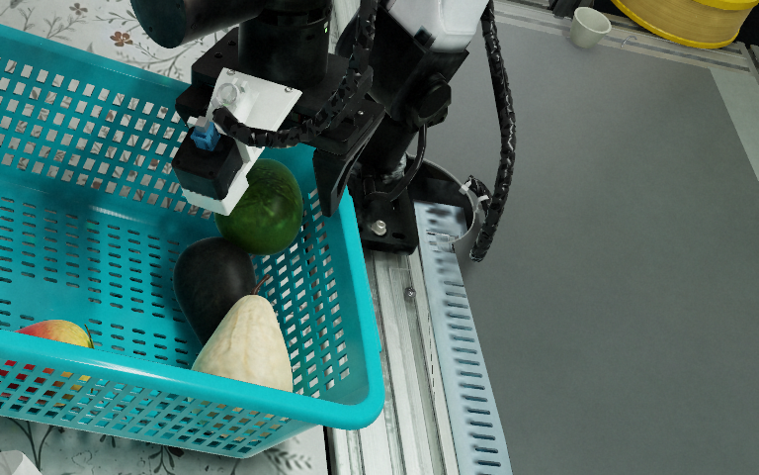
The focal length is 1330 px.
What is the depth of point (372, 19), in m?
0.697
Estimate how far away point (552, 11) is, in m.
1.375
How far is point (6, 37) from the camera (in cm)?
84.7
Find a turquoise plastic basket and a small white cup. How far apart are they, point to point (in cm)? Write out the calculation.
Turquoise plastic basket: pixel (357, 409), depth: about 78.9 cm
Small white cup: pixel (582, 35), depth: about 132.8 cm
Difference across the image: about 37.2 cm
Depth difference = 132.8 - 78.9 = 53.9 cm
Distance = sqrt(difference across the image^2 + depth difference^2) = sqrt(37.2^2 + 53.9^2) = 65.5 cm
